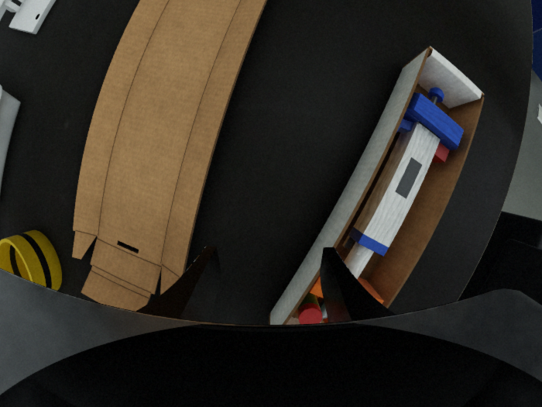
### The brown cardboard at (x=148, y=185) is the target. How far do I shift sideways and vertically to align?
10.9 cm to the left, 0.7 cm up.

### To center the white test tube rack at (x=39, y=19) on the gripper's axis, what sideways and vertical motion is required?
31.5 cm to the left, 21.4 cm up.

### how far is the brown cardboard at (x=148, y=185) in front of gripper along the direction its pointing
7.7 cm.

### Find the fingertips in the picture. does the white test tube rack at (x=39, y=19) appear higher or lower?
Higher.

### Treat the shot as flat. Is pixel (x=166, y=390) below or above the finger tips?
Below.

